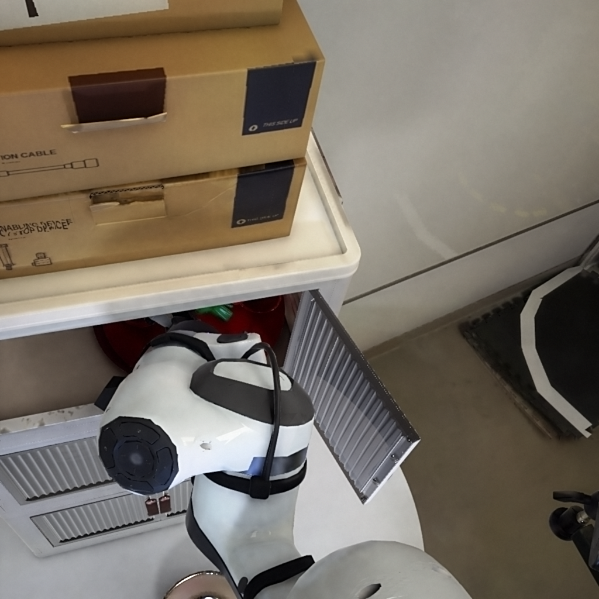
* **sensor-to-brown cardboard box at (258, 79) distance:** 45.9 cm
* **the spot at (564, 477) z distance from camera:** 221.6 cm
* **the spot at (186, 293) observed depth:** 58.4 cm
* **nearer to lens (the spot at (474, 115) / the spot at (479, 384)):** the spot at (474, 115)
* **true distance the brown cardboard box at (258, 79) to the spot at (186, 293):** 21.4 cm
